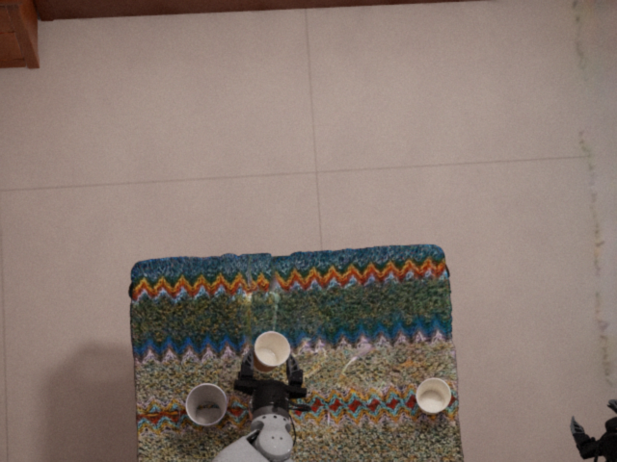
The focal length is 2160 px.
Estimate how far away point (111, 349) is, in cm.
534.4
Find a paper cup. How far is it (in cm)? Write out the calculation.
Position in the image: (275, 349)
Opposite edges: (271, 331), (271, 370)
Size in pixels = 370 - 331 = 39 px
Physical size ~ 8.2 cm
Depth = focal length * physical size / size in pixels = 2160 * 8.2 / 39 = 454.2 cm
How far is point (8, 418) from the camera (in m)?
5.30
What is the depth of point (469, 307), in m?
5.38
